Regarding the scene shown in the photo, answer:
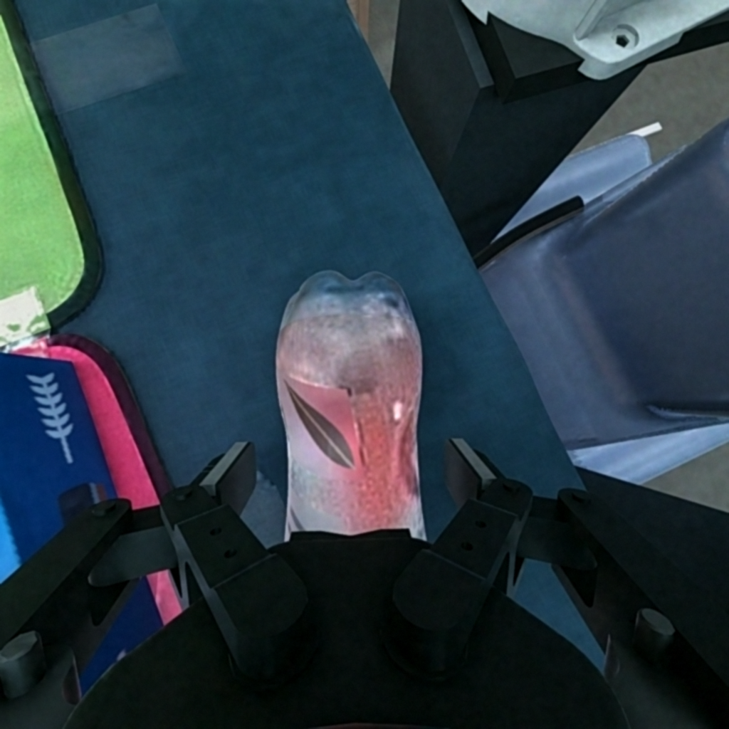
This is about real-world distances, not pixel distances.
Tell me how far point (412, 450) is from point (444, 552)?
63 mm

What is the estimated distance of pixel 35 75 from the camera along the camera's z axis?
190 mm

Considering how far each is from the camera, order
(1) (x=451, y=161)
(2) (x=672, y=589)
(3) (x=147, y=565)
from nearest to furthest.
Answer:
(2) (x=672, y=589) < (3) (x=147, y=565) < (1) (x=451, y=161)

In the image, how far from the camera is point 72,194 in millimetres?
183

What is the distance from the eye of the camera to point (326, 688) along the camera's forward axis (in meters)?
0.048

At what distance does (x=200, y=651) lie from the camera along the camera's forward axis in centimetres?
5.3

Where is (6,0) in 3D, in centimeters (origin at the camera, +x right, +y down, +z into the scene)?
(-22.0, -22.4, 19.5)

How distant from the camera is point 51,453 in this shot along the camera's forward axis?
0.461 ft

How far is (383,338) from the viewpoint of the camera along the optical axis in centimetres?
11.9

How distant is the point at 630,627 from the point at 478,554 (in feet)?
0.107

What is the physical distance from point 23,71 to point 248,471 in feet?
0.908

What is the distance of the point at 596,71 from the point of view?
192 mm

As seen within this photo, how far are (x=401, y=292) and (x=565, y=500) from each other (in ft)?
0.300

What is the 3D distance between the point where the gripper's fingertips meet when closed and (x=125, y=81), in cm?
26.2

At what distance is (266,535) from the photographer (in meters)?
0.170

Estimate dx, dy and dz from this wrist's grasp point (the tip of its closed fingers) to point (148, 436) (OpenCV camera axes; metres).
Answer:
(-0.110, -0.004, 0.022)

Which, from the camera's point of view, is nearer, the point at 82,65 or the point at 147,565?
the point at 147,565

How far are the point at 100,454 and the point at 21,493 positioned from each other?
0.043 metres

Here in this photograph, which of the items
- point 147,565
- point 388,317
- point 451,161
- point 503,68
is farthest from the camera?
point 451,161

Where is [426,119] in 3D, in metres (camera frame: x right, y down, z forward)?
(0.056, -0.221, 0.286)

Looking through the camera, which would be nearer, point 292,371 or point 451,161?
point 292,371

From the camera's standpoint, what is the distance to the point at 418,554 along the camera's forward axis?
6.2cm

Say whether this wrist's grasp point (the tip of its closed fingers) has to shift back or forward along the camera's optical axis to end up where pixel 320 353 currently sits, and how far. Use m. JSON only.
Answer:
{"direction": "back", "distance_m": 0.033}

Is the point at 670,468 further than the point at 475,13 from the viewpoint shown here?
Yes

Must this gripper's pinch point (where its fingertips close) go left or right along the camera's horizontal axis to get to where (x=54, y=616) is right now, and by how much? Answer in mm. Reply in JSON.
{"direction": "left", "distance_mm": 55}

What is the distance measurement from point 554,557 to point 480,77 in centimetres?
26.8

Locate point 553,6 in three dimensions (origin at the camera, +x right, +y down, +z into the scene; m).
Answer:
(0.106, -0.201, 0.178)
